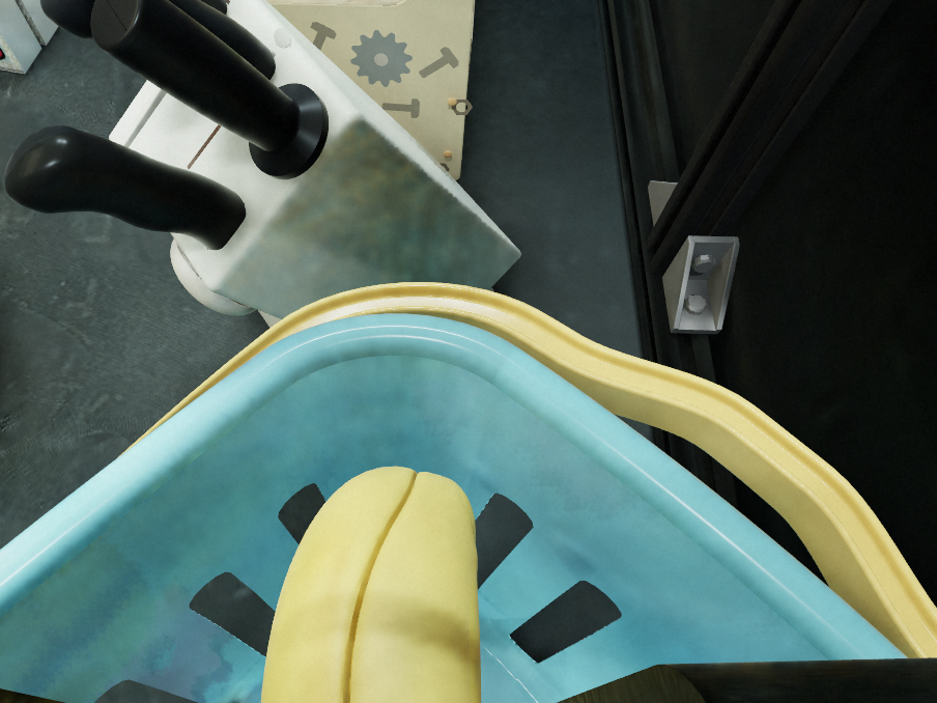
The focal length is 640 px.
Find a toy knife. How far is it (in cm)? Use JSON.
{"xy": [129, 181], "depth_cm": 14.0}
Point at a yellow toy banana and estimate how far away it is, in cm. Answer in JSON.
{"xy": [400, 575], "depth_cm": 9.2}
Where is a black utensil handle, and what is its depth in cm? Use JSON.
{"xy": [116, 26], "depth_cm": 11.7}
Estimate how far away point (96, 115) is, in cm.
34.1
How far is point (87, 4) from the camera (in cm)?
12.6
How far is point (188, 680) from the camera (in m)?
0.19
